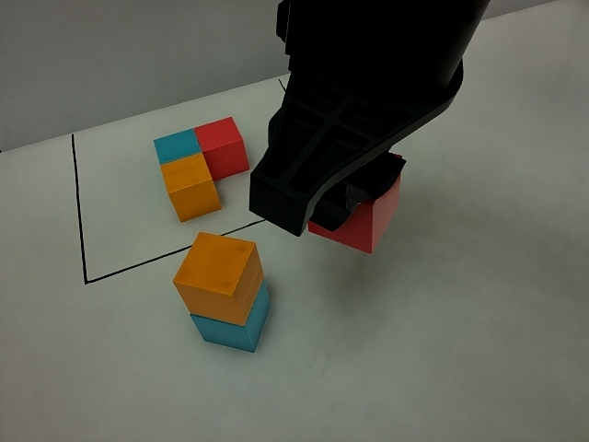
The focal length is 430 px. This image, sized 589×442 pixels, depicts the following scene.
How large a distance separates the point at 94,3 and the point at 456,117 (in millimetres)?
383

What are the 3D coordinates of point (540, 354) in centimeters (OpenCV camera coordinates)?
(16.7, 9.0, 29.2)

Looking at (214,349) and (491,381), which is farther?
(214,349)

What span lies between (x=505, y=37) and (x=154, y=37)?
436mm

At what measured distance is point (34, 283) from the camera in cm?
36.9

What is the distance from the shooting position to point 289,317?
1.072 ft

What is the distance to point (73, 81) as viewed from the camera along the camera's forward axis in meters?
0.464

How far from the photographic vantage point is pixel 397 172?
169mm

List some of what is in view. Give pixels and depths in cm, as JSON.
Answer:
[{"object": "orange block", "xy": [231, 295], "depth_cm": 25.1}, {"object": "blue block", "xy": [219, 336], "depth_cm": 30.4}]

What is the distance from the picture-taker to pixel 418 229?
1.211 ft

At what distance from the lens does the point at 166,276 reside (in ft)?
1.185

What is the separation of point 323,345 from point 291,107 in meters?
0.207

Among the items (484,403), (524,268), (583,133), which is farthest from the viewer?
(583,133)

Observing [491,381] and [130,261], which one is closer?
[491,381]

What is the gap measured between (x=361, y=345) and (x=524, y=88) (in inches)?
14.26

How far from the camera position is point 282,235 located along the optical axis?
0.379m

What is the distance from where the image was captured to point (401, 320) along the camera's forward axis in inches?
12.46

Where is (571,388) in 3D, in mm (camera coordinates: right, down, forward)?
(177, 107, 276)
